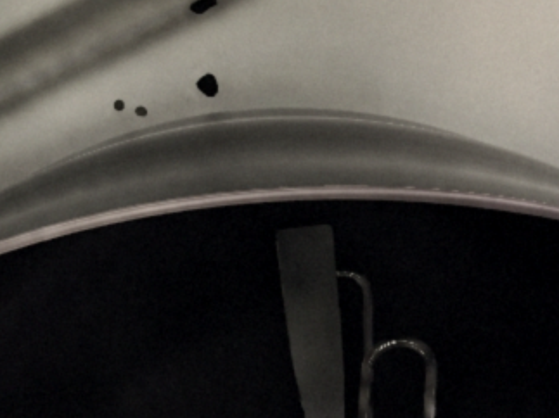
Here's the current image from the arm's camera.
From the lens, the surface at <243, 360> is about 191 millimeters away.
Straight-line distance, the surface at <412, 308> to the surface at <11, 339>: 110 millimeters.
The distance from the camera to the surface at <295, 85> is 174 millimeters.
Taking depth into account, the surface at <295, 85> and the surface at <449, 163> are 81 millimeters apart.
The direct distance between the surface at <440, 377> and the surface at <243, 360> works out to 55 millimeters.
